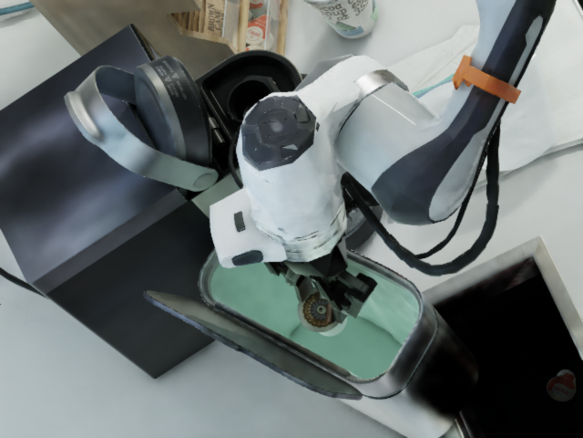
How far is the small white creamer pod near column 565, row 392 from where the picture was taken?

Approximately 2.31m

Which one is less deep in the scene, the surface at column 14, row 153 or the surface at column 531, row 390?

The surface at column 14, row 153

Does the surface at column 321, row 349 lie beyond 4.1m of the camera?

No

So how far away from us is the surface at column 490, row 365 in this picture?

Approximately 2.38m

